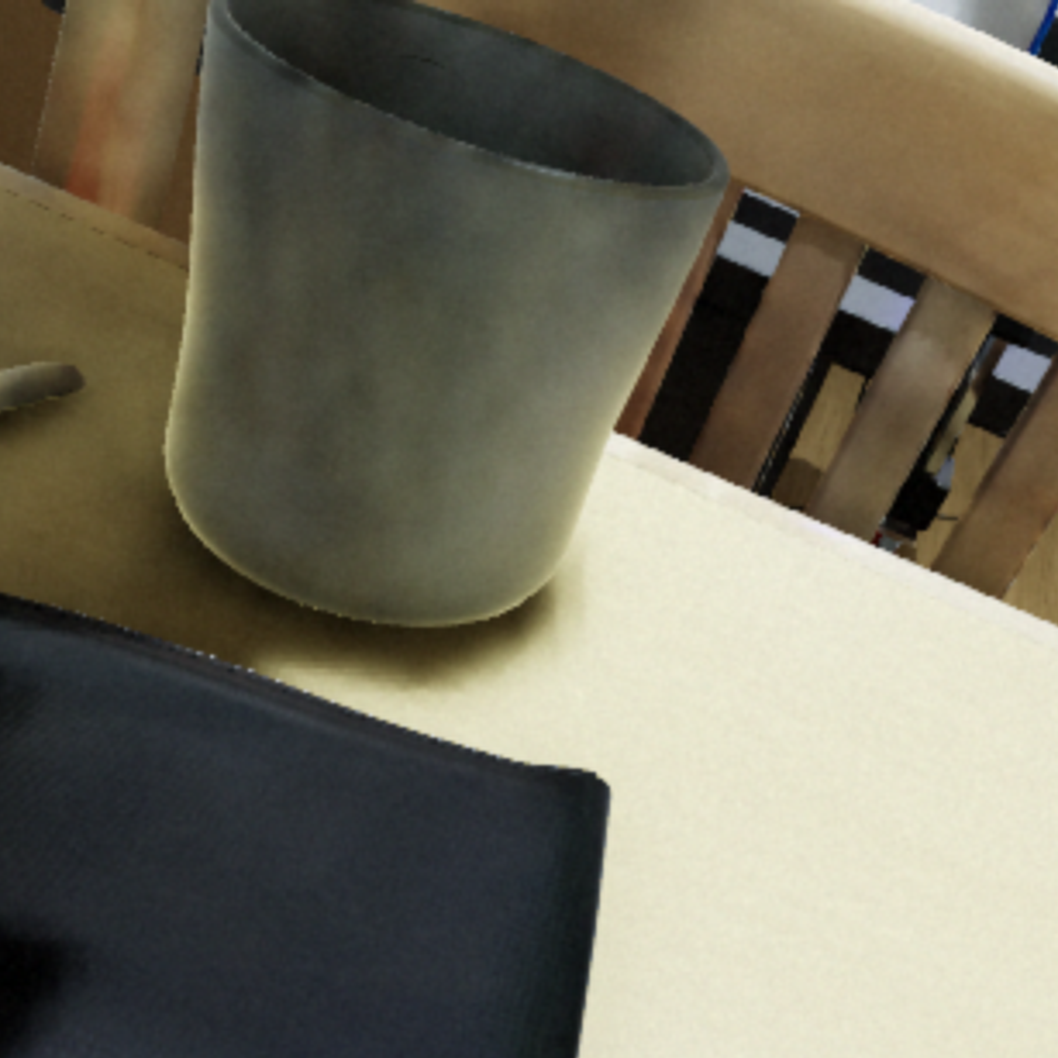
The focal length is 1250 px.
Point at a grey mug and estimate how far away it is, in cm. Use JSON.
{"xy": [453, 249], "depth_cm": 18.1}
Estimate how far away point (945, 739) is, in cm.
25.8
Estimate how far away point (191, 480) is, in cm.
22.1
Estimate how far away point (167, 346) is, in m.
0.283
